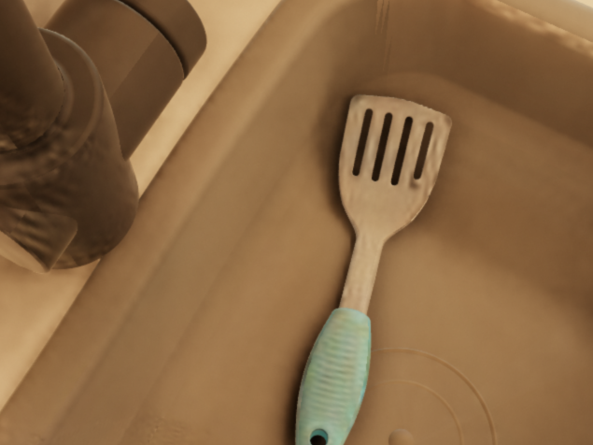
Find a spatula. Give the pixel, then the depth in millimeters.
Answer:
(370, 209), 280 millimeters

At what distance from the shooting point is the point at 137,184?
206 mm

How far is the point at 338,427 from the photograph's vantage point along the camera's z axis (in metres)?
0.244

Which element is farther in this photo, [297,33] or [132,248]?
[297,33]

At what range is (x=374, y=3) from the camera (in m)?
0.241

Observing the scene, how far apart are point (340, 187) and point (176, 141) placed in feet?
0.263

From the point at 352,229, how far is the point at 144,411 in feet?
0.311

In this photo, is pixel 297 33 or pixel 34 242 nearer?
pixel 34 242

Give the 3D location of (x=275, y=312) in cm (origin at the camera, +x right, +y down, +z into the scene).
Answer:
(-0.7, 3.0, 27.0)

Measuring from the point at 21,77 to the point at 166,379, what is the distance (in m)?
0.132

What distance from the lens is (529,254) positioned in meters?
0.281

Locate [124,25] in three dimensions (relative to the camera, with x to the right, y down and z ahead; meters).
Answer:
(-0.038, -0.043, 0.178)

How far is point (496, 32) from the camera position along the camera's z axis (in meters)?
0.244

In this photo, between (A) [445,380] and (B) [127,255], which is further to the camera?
(A) [445,380]

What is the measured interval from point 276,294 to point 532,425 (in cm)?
9.3

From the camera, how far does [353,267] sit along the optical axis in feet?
0.891

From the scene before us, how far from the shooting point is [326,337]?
258 millimetres

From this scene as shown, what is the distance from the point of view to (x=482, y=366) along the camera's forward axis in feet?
0.869
